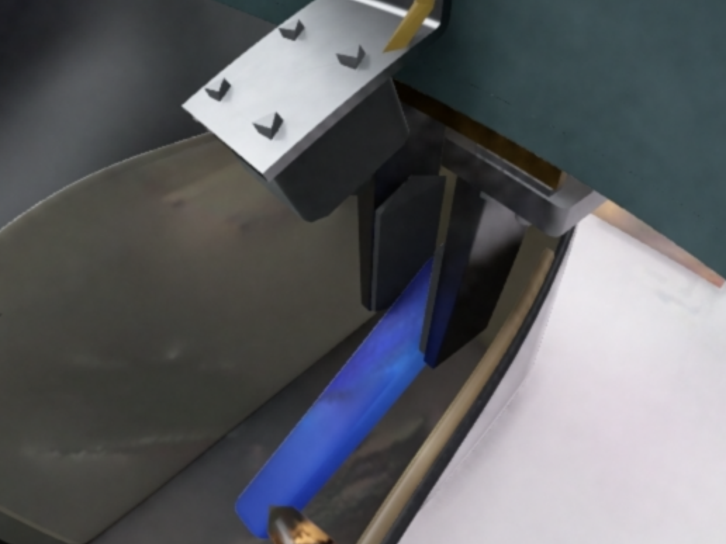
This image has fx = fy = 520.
(1) Is pixel (664,413) out past 100 mm from the camera? (yes/no)
Solution: yes
(2) Is the blue bar seen at (355,418) out past 120 mm from the camera? (yes/no)
Solution: yes
(3) Is pixel (549,461) out past 500 mm from the camera? (yes/no)
Solution: no
(4) Is pixel (320,65) out past 30 mm from the camera? (yes/no)
Solution: yes
